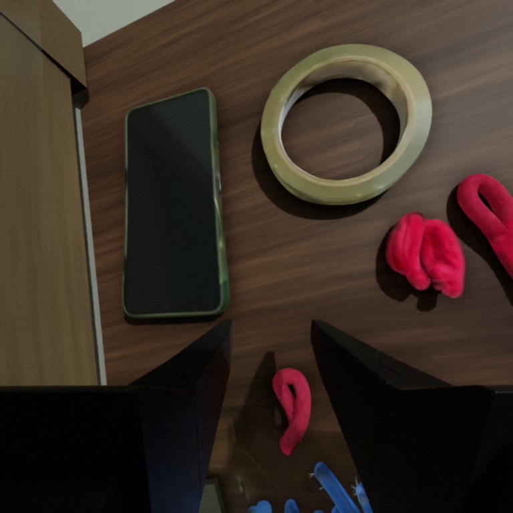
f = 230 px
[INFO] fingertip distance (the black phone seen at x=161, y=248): 0.100 m
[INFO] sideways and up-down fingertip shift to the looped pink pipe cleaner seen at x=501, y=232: right 0.119 m, up 0.043 m
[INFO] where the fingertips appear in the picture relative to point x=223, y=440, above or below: above
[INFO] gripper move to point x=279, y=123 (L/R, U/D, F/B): right 0.009 m, up 0.109 m, forward 0.067 m
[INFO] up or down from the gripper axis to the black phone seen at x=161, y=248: up
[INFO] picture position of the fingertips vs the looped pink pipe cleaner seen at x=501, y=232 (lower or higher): lower
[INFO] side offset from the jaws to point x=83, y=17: left 0.190 m
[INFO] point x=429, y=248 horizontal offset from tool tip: right 0.085 m
